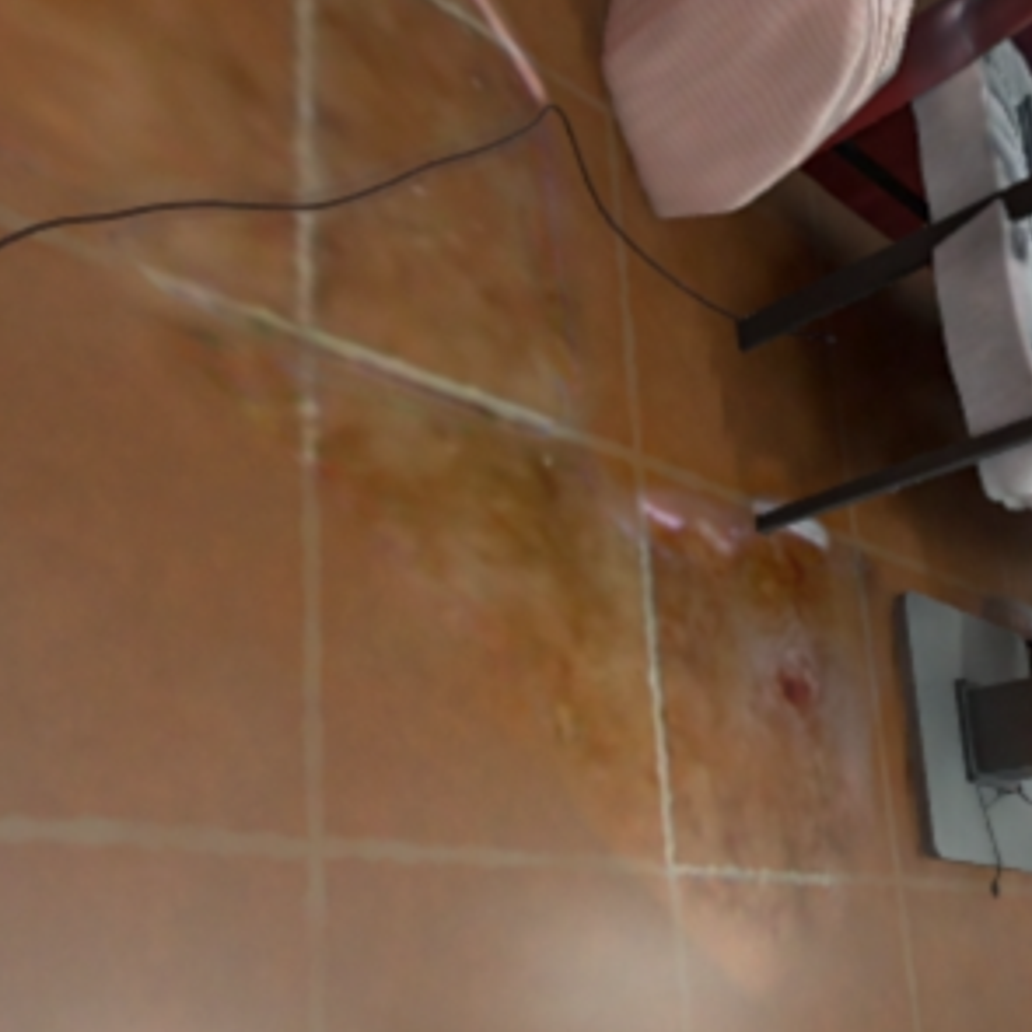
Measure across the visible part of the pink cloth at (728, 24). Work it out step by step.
Actual size ~ 47.3 cm
Edge pixels: (605, 24), (905, 24)
Size in the image = 905 - 605 = 300 px
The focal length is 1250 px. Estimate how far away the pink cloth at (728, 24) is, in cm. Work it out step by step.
Distance from the camera = focal length * actual size / size in the image = 1250 * 47.3 / 300 = 197.1 cm
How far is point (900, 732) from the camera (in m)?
2.216
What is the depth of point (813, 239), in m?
2.395
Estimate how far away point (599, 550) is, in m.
1.756
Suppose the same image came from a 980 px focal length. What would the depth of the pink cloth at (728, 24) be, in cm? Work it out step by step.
Distance from the camera = focal length * actual size / size in the image = 980 * 47.3 / 300 = 154.5 cm
